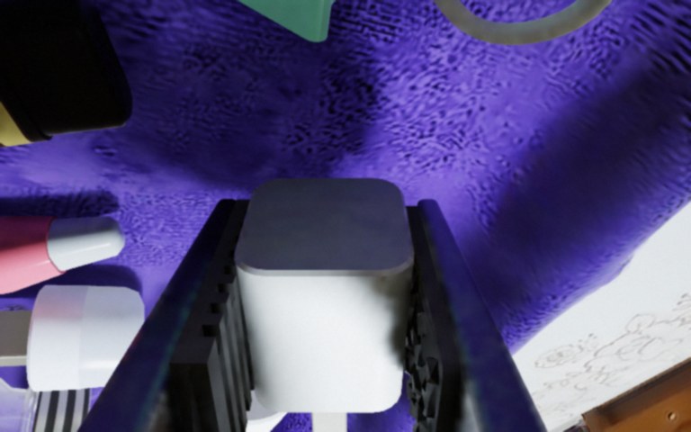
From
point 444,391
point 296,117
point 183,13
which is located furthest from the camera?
point 296,117

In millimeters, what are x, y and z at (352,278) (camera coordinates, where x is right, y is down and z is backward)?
(1, 8, -66)

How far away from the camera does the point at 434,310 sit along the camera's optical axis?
0.062m

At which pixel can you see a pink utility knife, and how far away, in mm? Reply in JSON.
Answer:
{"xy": [49, 241], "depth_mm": 97}

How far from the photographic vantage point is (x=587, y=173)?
0.100 meters

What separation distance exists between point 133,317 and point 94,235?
0.088ft

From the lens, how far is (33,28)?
6.8cm

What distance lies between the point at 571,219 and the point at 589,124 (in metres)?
0.019

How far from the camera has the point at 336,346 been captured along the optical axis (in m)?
0.073

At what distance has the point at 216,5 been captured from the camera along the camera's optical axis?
0.080 m

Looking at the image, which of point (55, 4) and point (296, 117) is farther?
point (296, 117)

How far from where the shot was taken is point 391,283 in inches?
2.64

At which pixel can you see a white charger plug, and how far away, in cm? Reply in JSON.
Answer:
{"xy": [323, 288], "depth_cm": 6.7}

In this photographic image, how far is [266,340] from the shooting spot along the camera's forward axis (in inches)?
2.87

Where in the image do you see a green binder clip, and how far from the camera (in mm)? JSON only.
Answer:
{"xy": [564, 22], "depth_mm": 41}

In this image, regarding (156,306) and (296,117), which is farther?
(296,117)

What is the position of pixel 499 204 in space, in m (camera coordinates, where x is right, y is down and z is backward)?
(0.036, -0.003, -0.119)

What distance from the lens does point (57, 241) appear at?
97 mm

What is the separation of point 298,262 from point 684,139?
0.069 metres

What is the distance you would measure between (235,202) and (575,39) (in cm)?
6.8
